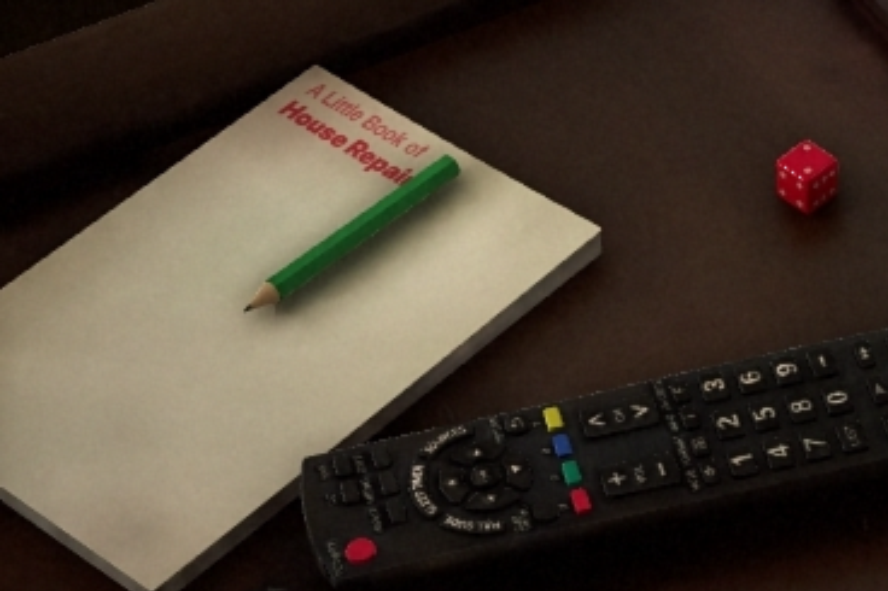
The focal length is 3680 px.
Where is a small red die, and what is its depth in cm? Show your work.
Position in the image: (809, 179)
Opposite edges: (779, 197), (833, 156)
Size in pixels = sqrt((833 - 779)^2 + (197 - 156)^2) = 68 px
Actual size: about 2.1 cm
Distance = focal length * actual size / size in pixels = 3680 * 2.1 / 68 = 113.6 cm
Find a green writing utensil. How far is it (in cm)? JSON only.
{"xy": [413, 186], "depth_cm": 111.6}
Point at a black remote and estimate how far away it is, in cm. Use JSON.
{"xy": [561, 510], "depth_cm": 101.7}
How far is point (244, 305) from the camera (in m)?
1.09
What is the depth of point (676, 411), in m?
1.04
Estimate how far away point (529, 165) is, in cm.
114.7
